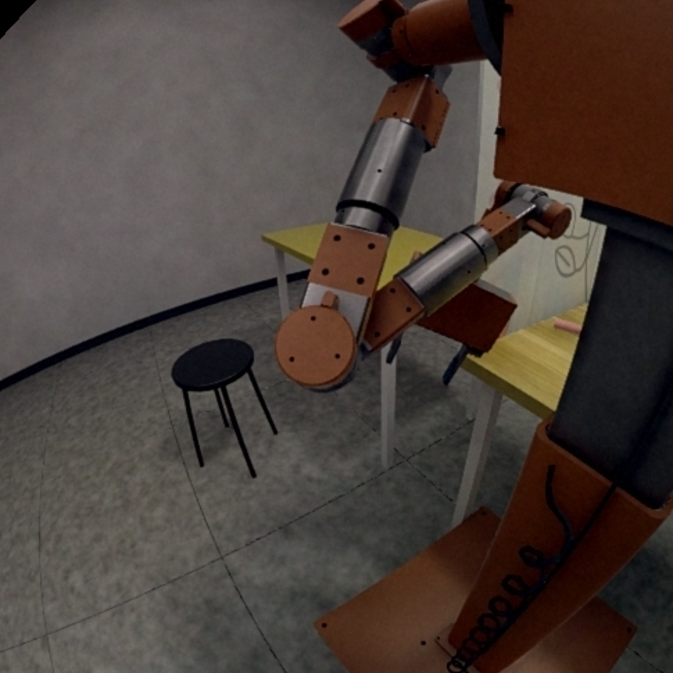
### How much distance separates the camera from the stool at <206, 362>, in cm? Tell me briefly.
It's about 128 centimeters away.

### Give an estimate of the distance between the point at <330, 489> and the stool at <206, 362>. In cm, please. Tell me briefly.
65 centimeters

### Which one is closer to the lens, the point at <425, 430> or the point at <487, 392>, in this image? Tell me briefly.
the point at <487, 392>

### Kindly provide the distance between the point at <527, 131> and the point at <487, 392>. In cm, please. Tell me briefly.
My estimate is 56 centimeters.

